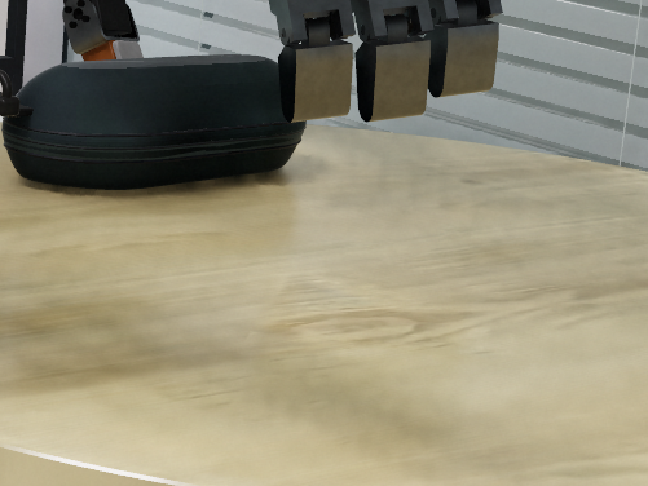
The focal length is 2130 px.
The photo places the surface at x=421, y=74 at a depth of one hundred centimetres.
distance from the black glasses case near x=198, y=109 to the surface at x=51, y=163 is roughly eight centimetres
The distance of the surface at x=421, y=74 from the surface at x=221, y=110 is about ten centimetres.
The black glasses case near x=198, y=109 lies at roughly one hundred two centimetres from the camera.
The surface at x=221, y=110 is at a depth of one hundred two centimetres.
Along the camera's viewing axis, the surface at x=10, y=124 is ninety-nine centimetres out.
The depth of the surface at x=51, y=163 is ninety-eight centimetres.
